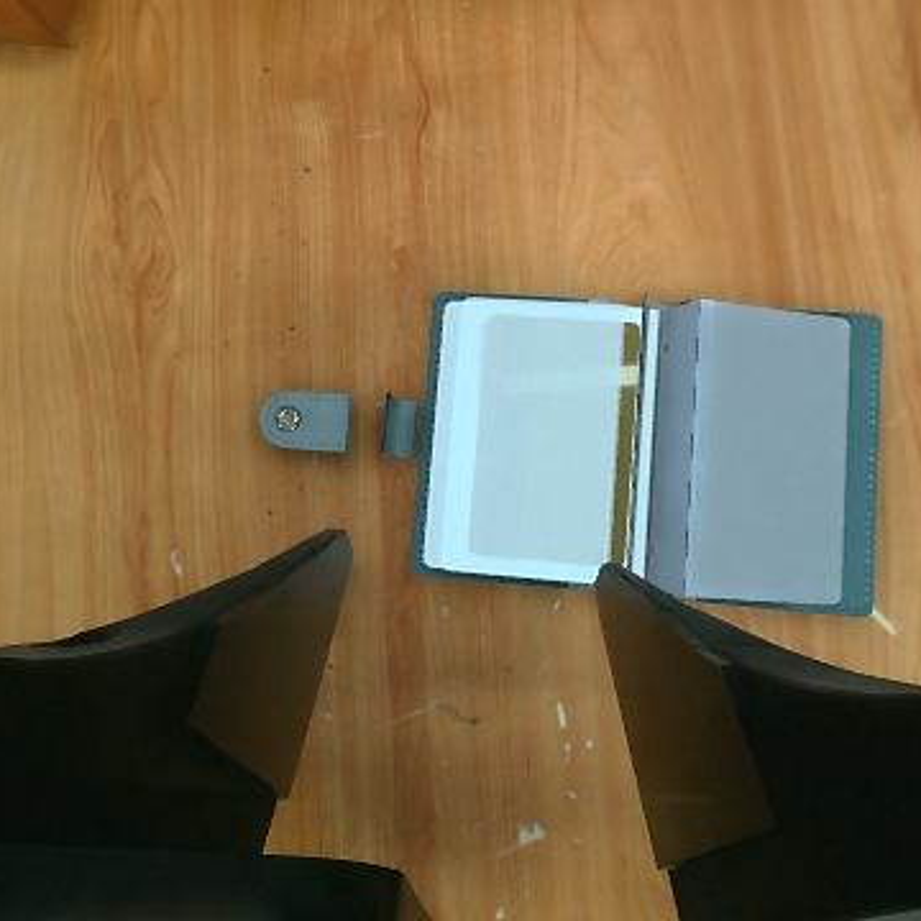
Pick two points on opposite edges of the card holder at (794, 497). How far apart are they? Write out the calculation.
True span ≈ 15.6 cm
Opposite edges: (422, 425), (877, 466)
Apparent span = √((877 - 422)² + (466 - 425)²) = 457 px
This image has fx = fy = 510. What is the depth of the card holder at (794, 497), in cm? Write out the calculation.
Distance from the camera = focal length × true span / apparent span = 510 × 15.6 / 457 = 17.4 cm
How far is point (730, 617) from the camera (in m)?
0.18
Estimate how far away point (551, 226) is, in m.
0.19
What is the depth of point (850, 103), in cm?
18.9
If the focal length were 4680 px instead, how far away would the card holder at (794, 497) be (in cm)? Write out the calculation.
Distance from the camera = focal length × true span / apparent span = 4680 × 15.6 / 457 = 159.8 cm
